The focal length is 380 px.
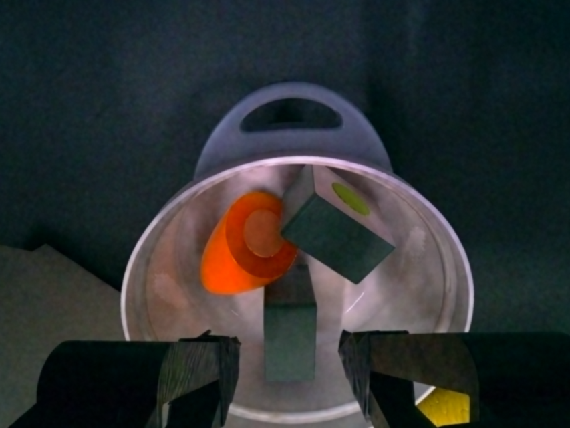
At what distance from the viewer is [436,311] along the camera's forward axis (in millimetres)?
143

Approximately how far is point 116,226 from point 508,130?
177 mm

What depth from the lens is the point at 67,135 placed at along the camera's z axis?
0.158 meters

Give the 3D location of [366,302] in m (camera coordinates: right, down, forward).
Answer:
(0.039, 0.043, 0.187)

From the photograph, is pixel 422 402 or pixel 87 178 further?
pixel 422 402

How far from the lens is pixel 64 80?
149mm

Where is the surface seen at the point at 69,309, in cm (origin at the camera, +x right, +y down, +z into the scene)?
(-8.9, 4.0, 15.4)

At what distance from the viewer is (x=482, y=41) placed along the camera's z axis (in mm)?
151

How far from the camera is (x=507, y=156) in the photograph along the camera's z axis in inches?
6.65

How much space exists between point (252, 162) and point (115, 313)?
0.111 meters

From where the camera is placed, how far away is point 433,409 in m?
0.199

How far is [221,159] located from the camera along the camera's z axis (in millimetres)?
113

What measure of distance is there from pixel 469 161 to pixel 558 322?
0.106 meters

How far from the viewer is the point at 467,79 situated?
0.511 ft

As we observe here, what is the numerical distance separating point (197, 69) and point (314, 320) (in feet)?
0.358

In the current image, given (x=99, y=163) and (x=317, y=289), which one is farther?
(x=317, y=289)

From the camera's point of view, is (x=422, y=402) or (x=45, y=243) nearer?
(x=45, y=243)
